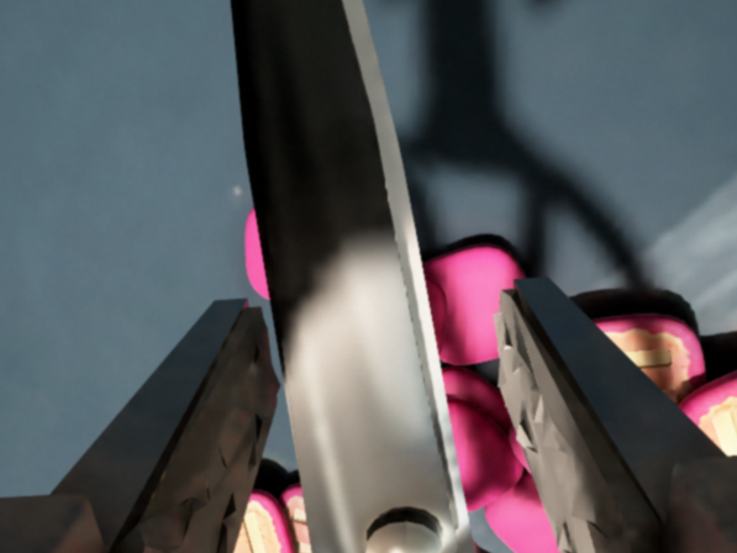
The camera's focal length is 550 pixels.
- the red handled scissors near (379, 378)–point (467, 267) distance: 117 mm
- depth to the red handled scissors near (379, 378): 63 mm
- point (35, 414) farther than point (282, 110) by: 213 mm
